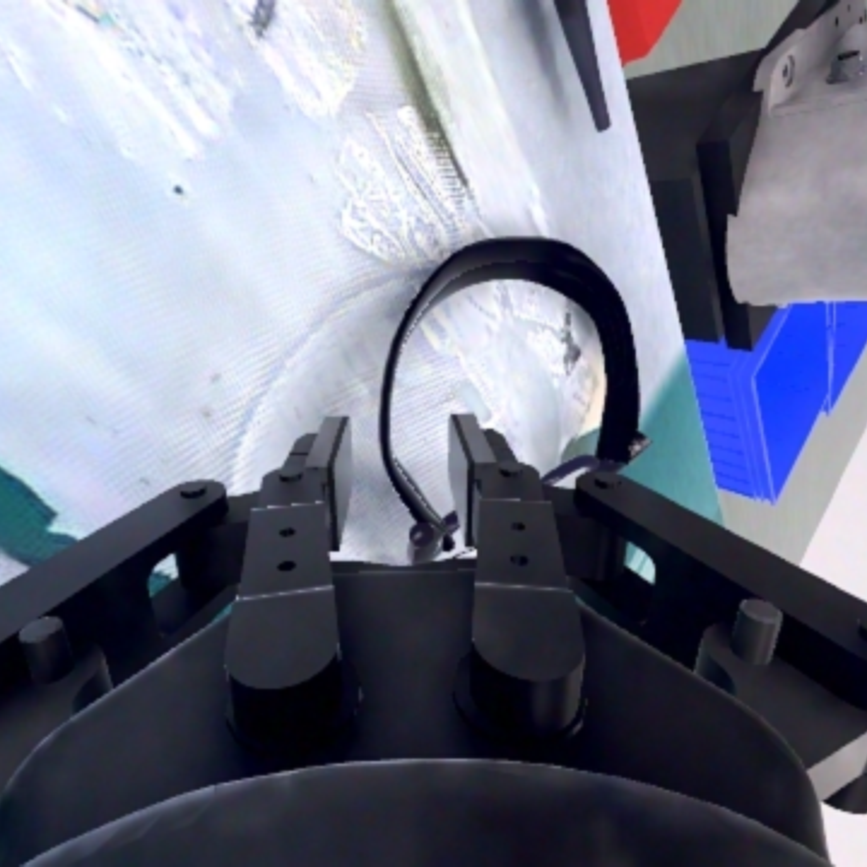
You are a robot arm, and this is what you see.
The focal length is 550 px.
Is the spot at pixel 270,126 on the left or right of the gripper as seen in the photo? Left.
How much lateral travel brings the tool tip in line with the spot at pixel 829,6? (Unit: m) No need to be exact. Right by 0.28 meters.
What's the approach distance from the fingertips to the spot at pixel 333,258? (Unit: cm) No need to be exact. 5 centimeters.
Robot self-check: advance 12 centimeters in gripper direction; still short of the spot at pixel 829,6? Yep.
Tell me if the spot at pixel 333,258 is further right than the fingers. Nope.
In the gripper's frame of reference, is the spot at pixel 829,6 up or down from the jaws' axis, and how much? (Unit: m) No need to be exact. Up by 0.19 meters.
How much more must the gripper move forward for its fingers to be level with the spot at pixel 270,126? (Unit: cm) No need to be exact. 4 centimeters.
